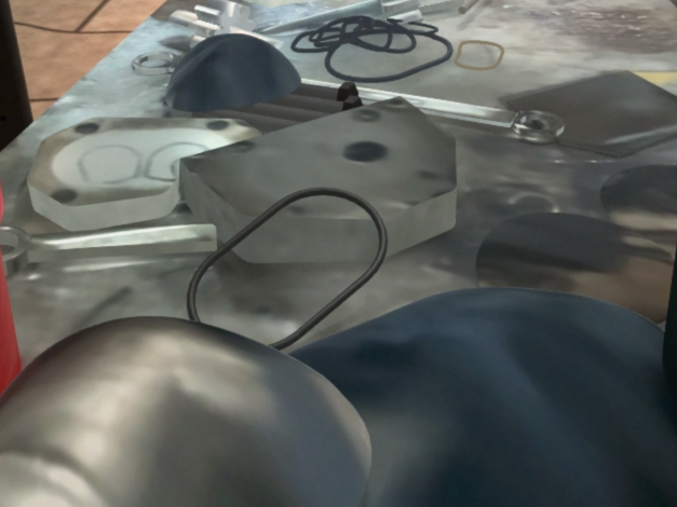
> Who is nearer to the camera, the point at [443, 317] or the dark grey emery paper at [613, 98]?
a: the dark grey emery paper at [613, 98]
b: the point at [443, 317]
b
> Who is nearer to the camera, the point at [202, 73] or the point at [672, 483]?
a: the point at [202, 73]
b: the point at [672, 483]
b
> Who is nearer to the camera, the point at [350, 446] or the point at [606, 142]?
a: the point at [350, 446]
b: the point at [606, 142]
a
